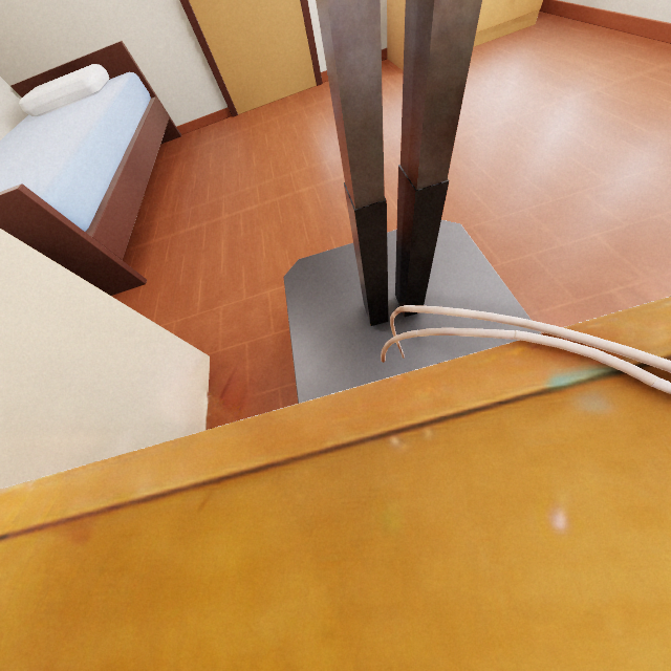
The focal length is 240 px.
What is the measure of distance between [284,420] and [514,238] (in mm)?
1295

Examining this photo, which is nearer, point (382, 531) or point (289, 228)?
point (382, 531)

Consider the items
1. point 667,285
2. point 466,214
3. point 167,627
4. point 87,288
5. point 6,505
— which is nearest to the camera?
point 167,627

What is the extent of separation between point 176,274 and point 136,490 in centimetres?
158.2

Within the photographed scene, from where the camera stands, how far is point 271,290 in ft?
3.800

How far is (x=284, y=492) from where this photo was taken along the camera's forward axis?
0.226 ft

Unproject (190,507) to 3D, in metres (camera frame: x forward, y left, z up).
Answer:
(0.072, 0.043, -0.051)

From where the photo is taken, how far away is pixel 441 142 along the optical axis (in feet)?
1.021

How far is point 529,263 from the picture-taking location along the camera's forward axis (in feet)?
3.119

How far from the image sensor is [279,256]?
1.263 metres

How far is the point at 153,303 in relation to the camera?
4.215ft

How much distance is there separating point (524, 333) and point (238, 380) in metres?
1.011

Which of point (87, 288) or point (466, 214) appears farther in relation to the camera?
point (466, 214)

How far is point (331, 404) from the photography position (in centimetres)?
7.8

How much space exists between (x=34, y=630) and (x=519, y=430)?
14.1 centimetres

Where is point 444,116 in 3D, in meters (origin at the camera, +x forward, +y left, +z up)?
(0.289, -0.129, 0.261)

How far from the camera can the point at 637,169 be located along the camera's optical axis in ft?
3.494
